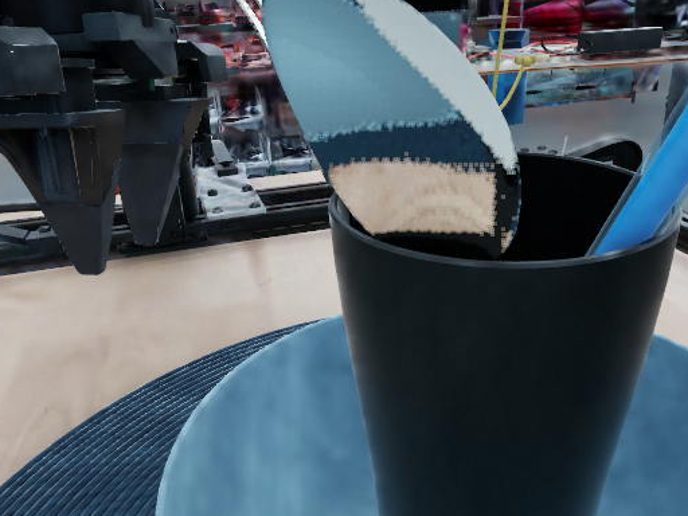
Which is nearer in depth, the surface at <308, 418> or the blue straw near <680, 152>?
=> blue straw near <680, 152>
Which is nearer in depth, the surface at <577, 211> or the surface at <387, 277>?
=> surface at <387, 277>
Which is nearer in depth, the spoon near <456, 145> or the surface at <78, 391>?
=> spoon near <456, 145>
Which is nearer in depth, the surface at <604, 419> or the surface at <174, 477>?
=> surface at <604, 419>
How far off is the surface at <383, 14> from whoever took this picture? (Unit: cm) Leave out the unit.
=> 8.0
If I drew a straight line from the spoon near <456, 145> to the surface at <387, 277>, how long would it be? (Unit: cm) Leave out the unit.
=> 2.9
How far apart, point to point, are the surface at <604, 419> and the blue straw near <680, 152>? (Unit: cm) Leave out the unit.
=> 5.9
